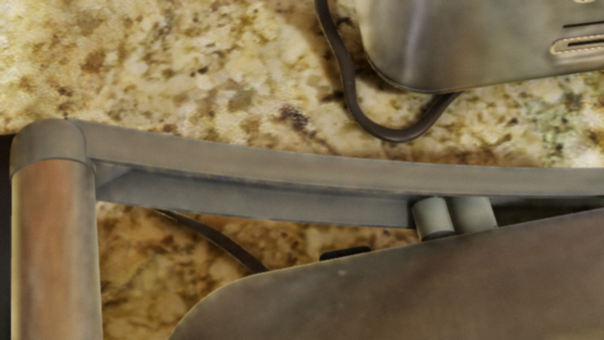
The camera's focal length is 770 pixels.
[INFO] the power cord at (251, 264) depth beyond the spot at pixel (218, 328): 143 mm
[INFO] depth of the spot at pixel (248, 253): 388 mm
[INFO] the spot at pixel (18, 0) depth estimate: 479 mm
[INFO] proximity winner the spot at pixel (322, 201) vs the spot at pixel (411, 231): the spot at pixel (322, 201)
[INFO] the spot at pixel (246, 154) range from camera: 223 mm
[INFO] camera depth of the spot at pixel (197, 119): 434 mm
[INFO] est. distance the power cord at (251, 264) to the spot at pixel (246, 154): 170 mm
